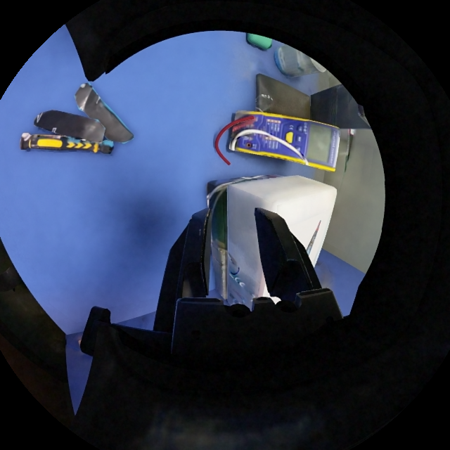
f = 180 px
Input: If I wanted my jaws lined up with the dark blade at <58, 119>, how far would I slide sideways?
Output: 18.0 cm to the left
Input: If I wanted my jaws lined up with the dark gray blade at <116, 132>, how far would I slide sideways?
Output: 12.3 cm to the left
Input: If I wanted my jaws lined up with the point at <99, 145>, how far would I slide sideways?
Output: 13.6 cm to the left
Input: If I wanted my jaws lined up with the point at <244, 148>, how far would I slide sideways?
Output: 2.5 cm to the right
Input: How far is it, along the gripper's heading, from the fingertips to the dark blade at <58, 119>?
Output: 6.3 cm
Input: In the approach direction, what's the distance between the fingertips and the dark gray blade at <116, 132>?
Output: 9.4 cm
